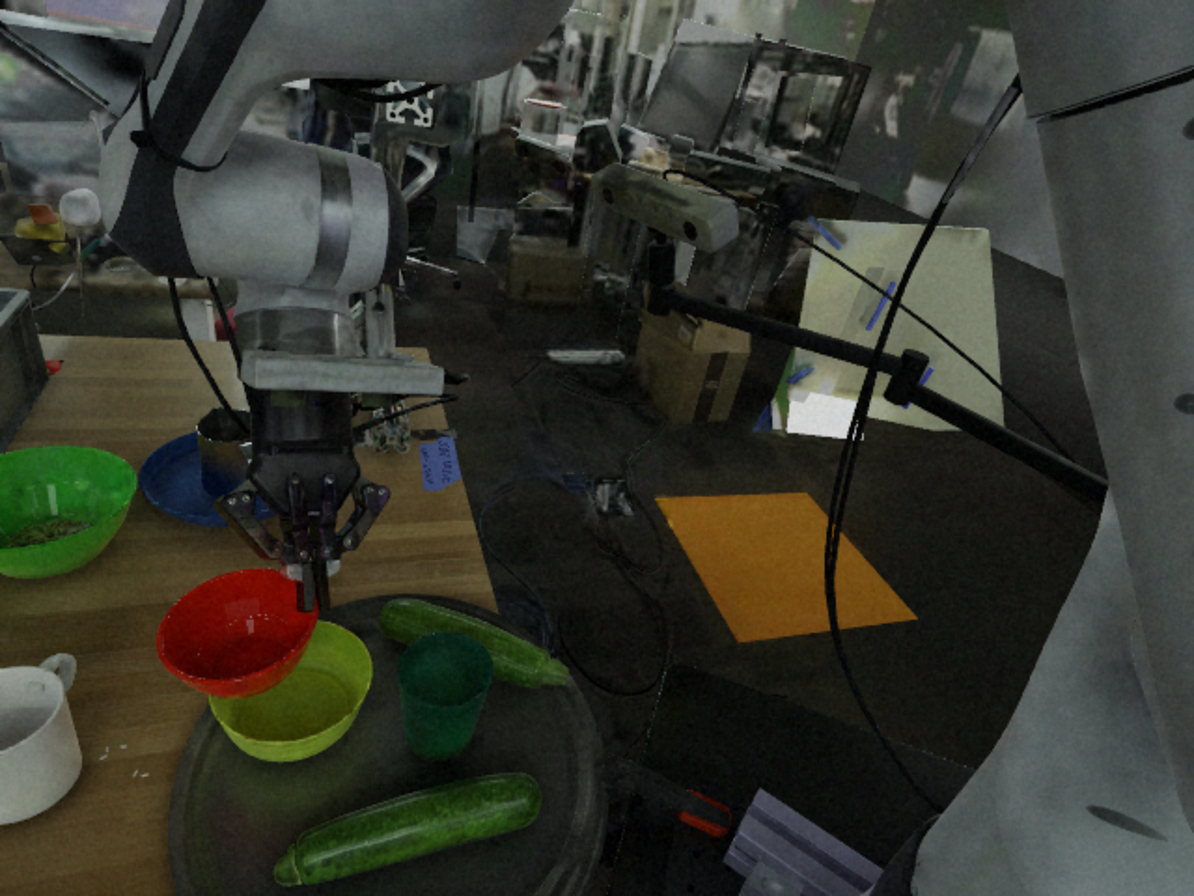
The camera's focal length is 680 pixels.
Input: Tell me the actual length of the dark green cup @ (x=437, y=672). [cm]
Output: About 10.1 centimetres, I think.
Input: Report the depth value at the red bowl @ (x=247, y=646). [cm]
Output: Looks like 55.0 centimetres.
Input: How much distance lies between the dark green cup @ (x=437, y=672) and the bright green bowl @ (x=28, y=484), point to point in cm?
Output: I get 47.8 centimetres.
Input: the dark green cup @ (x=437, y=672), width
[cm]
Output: Something like 6.9 centimetres.
